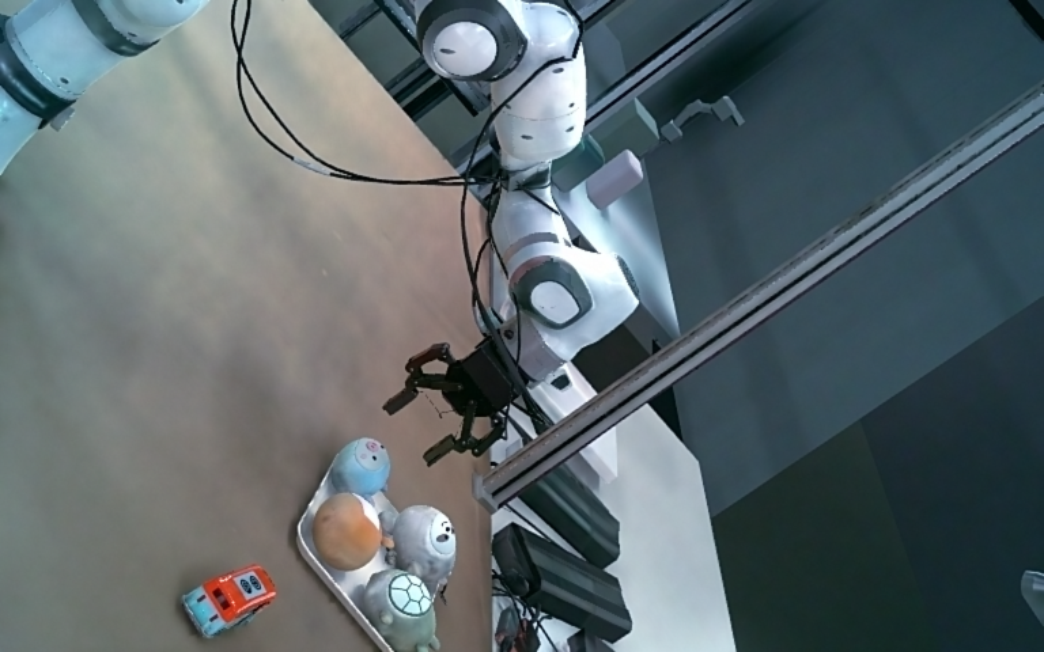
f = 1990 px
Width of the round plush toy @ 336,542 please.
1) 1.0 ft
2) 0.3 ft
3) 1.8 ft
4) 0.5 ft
2
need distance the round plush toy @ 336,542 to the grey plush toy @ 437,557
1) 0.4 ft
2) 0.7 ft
2
